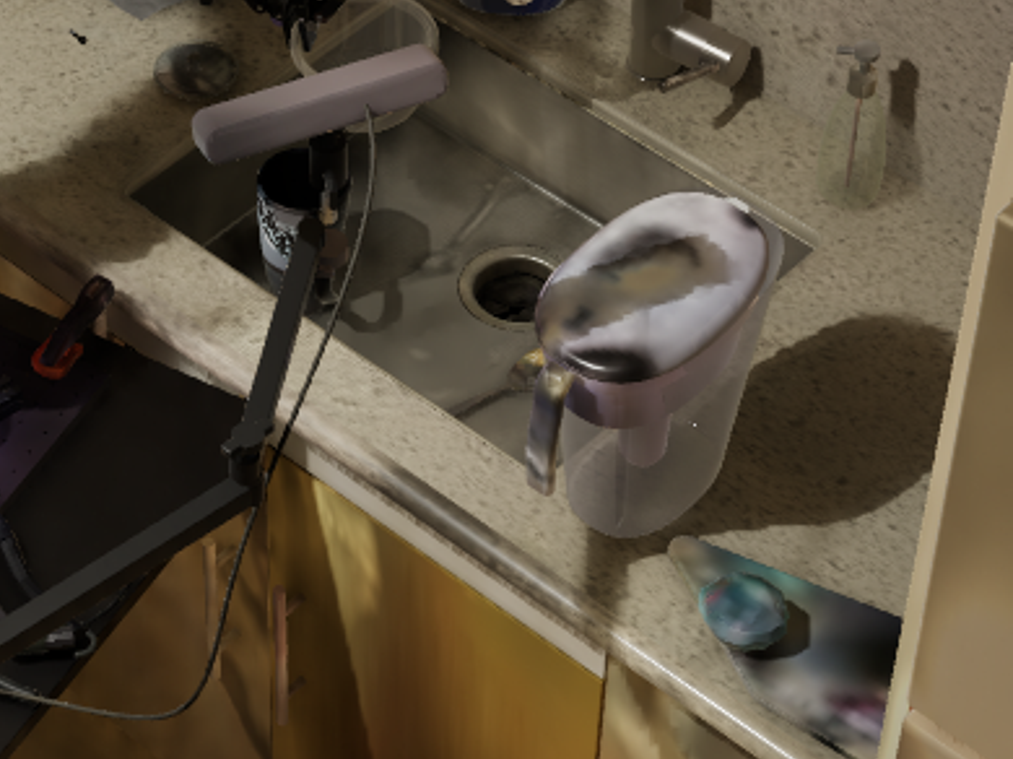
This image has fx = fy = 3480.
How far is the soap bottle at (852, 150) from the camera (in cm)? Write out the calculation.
True size ~ 6.1 cm
Endpoints: (818, 150), (885, 150)
Size in pixels = 885 - 818 = 67 px
Depth = focal length * true size / size in pixels = 3480 * 6.1 / 67 = 316.8 cm
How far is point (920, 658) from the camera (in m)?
2.369
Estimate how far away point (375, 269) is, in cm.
339.1
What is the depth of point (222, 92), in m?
3.327
